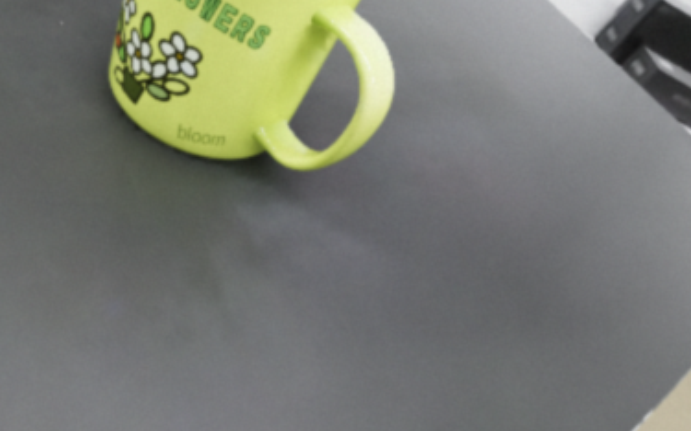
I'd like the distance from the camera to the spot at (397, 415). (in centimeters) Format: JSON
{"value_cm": 18.7}

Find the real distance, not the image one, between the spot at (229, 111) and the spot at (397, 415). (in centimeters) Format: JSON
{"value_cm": 12.7}

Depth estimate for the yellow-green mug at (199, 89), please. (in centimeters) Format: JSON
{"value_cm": 18.6}

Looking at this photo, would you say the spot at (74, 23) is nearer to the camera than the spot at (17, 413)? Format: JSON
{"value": false}

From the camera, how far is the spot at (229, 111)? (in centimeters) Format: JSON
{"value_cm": 19.5}

